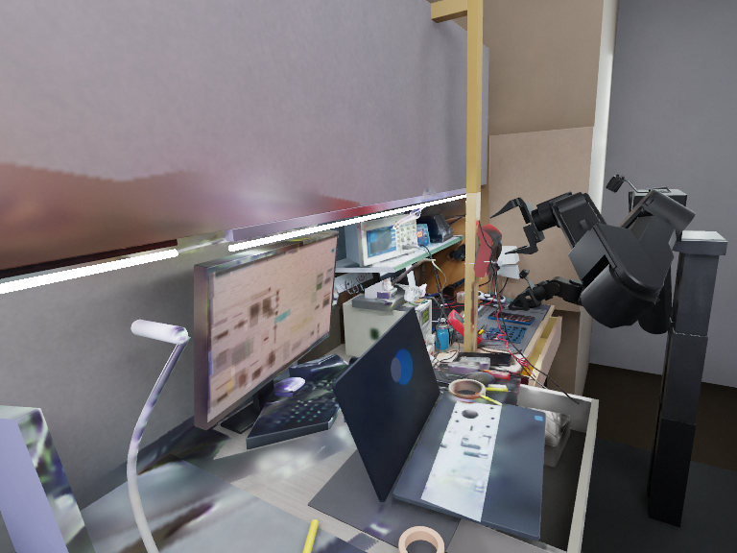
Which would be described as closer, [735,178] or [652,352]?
[735,178]

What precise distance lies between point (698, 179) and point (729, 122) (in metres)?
0.306

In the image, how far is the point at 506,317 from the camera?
163.4 cm

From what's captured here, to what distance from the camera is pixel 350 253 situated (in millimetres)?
1364

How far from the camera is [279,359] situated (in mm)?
1021

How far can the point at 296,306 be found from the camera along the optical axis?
1.049 meters

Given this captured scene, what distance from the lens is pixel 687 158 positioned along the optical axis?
232.6cm

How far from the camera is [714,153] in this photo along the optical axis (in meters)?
2.261

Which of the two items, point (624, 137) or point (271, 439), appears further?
point (624, 137)

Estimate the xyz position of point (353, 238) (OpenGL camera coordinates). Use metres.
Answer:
(-0.048, 0.122, -1.331)

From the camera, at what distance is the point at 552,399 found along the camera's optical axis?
1.128 metres

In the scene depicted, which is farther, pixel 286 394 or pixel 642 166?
pixel 642 166

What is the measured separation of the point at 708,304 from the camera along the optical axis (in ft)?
3.601

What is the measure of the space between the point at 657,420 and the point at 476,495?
35.96 inches

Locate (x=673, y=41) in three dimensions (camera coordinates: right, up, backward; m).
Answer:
(1.648, 1.269, -2.243)

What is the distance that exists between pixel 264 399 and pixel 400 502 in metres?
0.461

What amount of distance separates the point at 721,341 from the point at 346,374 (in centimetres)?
273.3

